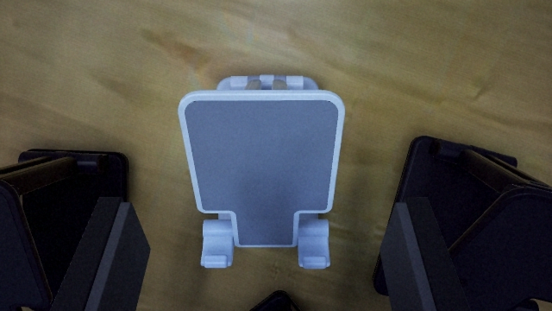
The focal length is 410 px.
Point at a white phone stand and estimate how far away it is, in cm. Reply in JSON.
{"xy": [266, 137], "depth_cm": 16.4}
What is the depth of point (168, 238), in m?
0.279
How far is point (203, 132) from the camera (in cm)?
16.2
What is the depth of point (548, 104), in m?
0.268
